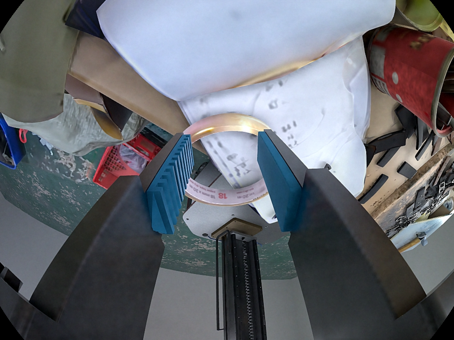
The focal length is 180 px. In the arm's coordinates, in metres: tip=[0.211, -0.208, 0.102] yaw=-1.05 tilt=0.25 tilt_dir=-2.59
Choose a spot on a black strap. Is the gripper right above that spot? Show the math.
Black strap: pixel (407, 172)
Spot straight below the gripper: (223, 114)
Error right in the image ≈ 0.272 m
Error up in the image ≈ -0.081 m
Image right, in the arm's axes = (cos(yaw), sin(yaw)) = (cos(-1.05), sin(-1.05)) = (0.498, -0.867)
Image up, in the arm's axes = (-sin(yaw), cos(yaw)) = (0.867, 0.498)
Move = error right × image right + error up × image up = 0.272 × (0.498, -0.867) + (-0.081) × (0.867, 0.498) = (0.065, -0.276) m
New position = tip + move = (0.211, -0.208) + (0.065, -0.276) = (0.276, -0.484) m
Length of the move = √(0.065² + (-0.276)²) = 0.284 m
Lined up (within 0.02 m)? 0.284 ≥ 0.02, so no
